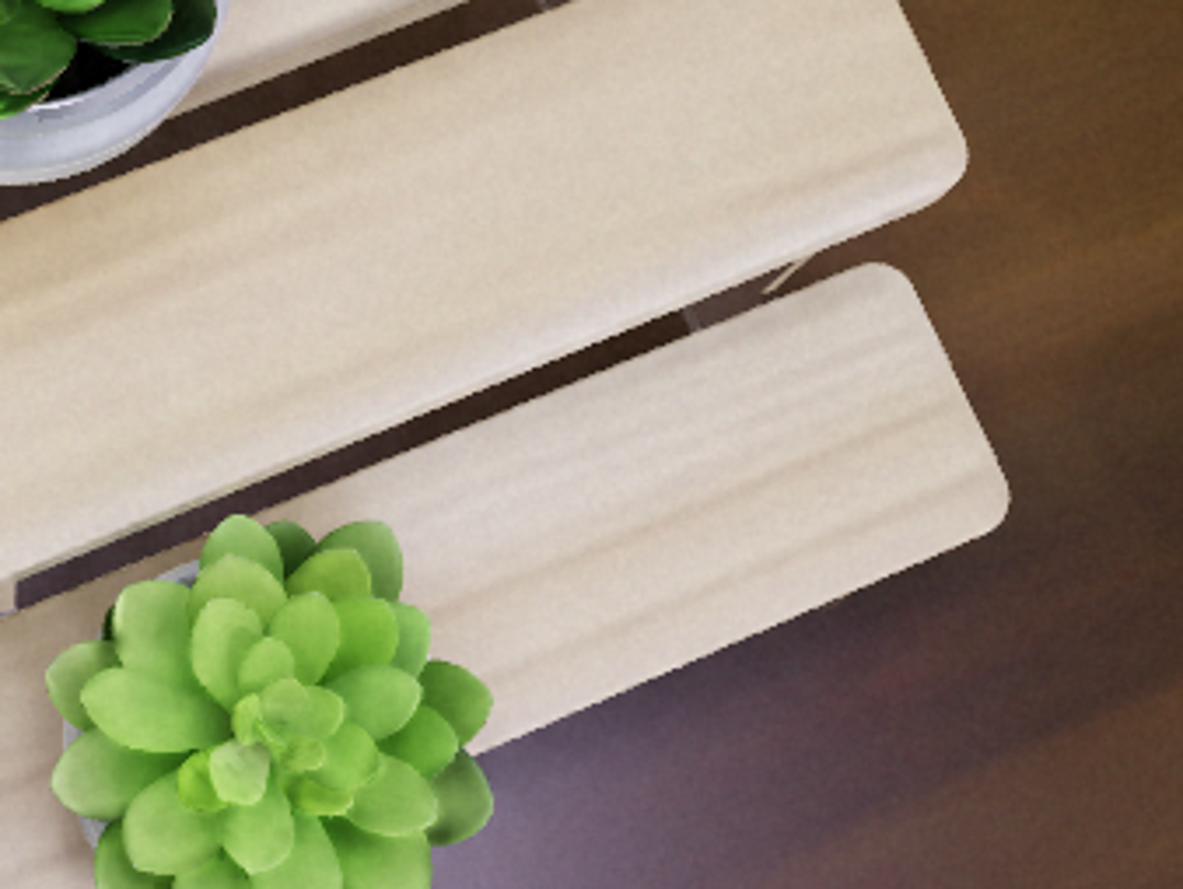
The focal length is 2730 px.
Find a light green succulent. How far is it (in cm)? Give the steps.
Position in the image: (285, 799)
Endpoints: (95, 851), (429, 647)
Size in the image = sqrt((429 - 95)^2 + (851 - 647)^2) = 391 px
Real size: about 6.0 cm
Depth = focal length * real size / size in the image = 2730 * 6.0 / 391 = 41.9 cm
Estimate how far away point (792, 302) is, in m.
0.50
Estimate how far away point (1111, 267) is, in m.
0.56
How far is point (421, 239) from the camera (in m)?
0.45
